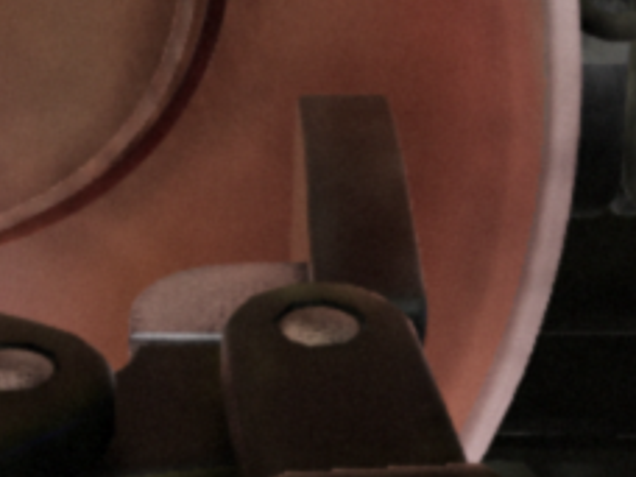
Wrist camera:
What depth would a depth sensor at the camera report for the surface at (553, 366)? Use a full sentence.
The camera depth at the surface at (553, 366) is 14.4 inches.

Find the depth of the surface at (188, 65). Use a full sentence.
The image puts the surface at (188, 65) at a depth of 7.0 inches.

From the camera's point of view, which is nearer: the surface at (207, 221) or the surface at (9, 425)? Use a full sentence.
Between the surface at (207, 221) and the surface at (9, 425), the one that comes first in depth is the surface at (9, 425).

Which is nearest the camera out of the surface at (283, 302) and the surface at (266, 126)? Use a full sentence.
Of the surface at (266, 126) and the surface at (283, 302), the one nearer the lens is the surface at (283, 302).

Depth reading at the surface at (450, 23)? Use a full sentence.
The camera sees the surface at (450, 23) at a depth of 6.4 inches.

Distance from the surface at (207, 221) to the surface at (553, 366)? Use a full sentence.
The distance of the surface at (553, 366) from the surface at (207, 221) is about 7.4 inches.

